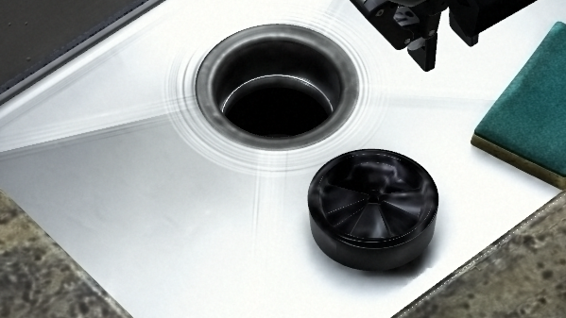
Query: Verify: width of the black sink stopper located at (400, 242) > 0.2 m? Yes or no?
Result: no
